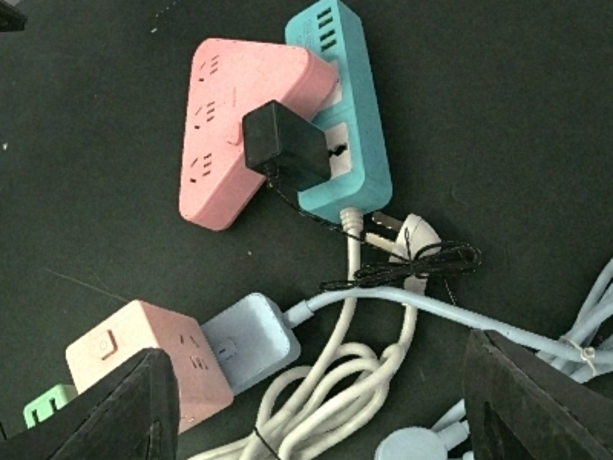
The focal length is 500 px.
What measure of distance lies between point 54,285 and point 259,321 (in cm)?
20.1

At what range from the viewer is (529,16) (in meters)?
0.33

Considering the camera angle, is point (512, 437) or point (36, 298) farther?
point (36, 298)

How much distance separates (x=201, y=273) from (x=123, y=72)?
0.22 meters

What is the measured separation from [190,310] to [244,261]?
0.166 feet

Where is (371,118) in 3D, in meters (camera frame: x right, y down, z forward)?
(0.041, -0.070, 0.308)

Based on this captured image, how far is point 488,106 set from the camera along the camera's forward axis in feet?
1.05

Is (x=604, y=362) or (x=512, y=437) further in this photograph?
(x=604, y=362)

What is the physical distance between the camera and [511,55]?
1.077 ft

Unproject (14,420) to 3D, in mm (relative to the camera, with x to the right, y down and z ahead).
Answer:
(-240, 162, 348)

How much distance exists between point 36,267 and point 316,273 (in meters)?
0.25

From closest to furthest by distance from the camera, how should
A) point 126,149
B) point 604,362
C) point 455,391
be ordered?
point 604,362 < point 455,391 < point 126,149

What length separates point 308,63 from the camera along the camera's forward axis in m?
0.28

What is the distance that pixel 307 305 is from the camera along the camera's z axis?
292 mm

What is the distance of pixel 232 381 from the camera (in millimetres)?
281

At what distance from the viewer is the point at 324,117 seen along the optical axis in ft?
1.01

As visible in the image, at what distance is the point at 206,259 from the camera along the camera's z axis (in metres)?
0.34
